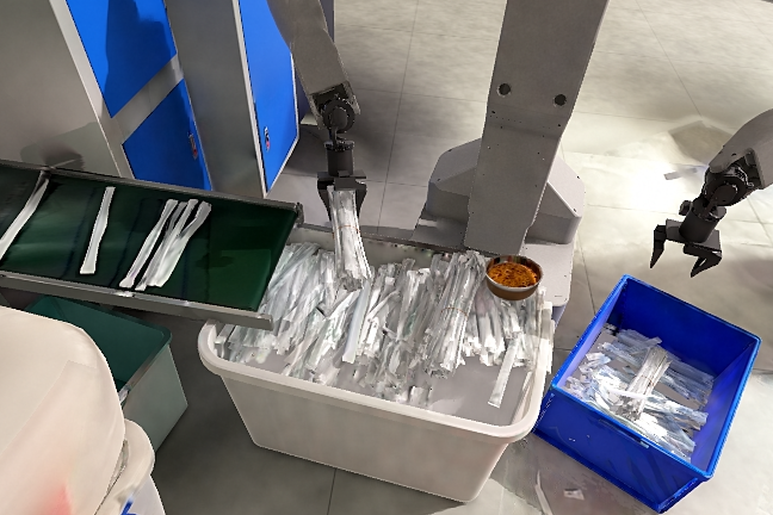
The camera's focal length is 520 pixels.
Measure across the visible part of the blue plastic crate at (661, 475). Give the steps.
Real size ≈ 57.7 cm
Edges: (606, 480), (693, 305)
Size in the image = √((693 − 606)² + (480 − 305)²) = 195 px
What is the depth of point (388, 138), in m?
2.421
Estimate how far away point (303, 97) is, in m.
2.197
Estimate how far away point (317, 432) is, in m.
1.205
